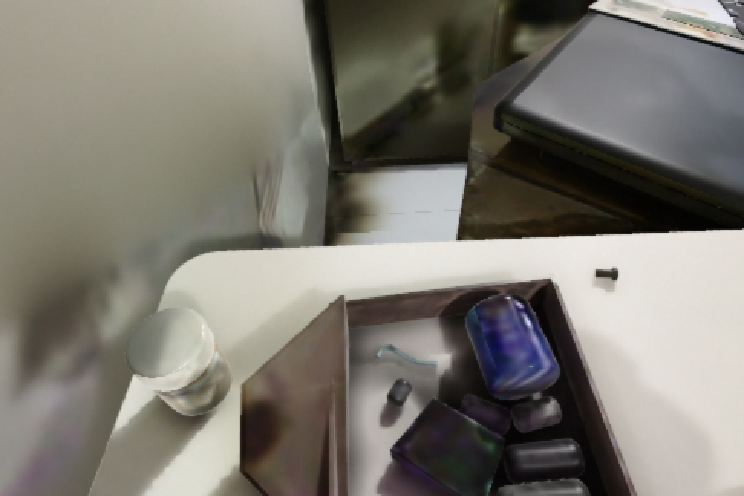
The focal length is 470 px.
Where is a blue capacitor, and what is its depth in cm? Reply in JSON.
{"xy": [516, 357], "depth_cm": 13.6}
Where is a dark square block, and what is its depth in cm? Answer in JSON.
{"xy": [441, 437], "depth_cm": 13.6}
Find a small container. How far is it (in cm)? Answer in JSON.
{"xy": [192, 360], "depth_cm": 13.5}
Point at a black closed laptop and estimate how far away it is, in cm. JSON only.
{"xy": [737, 127], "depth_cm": 34.3}
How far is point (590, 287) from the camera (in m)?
0.179
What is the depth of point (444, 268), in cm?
19.0
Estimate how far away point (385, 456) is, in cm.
14.1
